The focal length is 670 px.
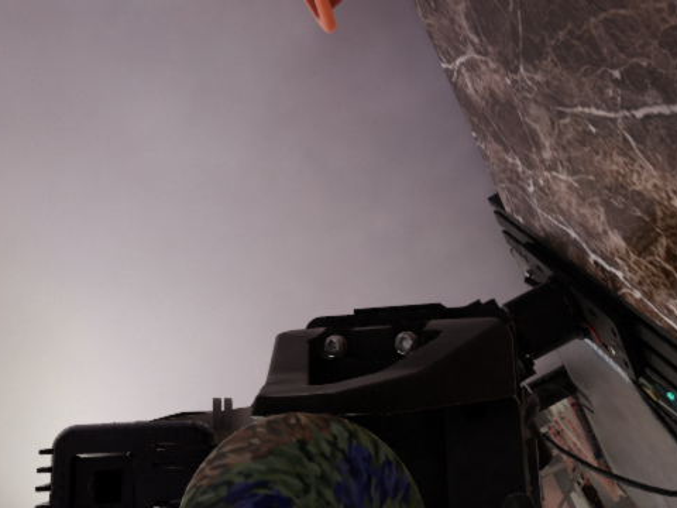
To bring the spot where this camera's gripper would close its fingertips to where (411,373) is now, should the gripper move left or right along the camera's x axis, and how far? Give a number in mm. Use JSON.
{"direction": "right", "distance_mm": 19}

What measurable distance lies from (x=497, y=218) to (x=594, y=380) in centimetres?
22.9

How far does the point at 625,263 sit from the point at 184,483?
420 millimetres

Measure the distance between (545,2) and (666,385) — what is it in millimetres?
347

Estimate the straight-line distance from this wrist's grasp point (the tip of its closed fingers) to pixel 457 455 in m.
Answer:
0.09

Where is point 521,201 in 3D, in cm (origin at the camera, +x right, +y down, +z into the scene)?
(19.3, -5.6, 70.9)

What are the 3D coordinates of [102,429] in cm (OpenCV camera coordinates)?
(-7.2, 5.3, 20.1)

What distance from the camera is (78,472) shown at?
0.20 metres

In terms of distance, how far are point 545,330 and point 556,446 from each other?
4.14 inches

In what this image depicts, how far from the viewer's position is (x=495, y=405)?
178mm

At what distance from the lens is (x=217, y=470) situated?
113mm

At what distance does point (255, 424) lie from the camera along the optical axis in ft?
0.38

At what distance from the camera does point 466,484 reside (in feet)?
0.58

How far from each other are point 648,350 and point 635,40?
32.0 cm

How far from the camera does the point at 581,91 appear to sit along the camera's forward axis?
43.0cm

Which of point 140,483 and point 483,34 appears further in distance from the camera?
point 483,34

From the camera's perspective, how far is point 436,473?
0.610 feet

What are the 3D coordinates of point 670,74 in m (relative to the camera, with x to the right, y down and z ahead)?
(0.161, -0.087, 0.327)

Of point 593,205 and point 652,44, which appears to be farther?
point 593,205

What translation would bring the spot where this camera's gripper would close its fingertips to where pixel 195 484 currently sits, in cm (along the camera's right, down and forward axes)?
(-2.0, -0.4, 1.5)

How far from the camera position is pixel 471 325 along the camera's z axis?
17.2 cm

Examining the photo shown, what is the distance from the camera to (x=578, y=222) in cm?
56.9

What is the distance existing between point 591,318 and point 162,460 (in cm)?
50.5

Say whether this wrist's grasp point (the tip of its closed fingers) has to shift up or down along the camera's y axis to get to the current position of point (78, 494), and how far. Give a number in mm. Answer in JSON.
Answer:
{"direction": "down", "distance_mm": 29}

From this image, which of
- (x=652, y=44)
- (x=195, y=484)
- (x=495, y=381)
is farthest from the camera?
(x=652, y=44)

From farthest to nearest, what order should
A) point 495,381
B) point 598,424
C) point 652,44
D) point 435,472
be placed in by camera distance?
point 598,424
point 652,44
point 435,472
point 495,381

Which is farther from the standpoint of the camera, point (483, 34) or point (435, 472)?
point (483, 34)
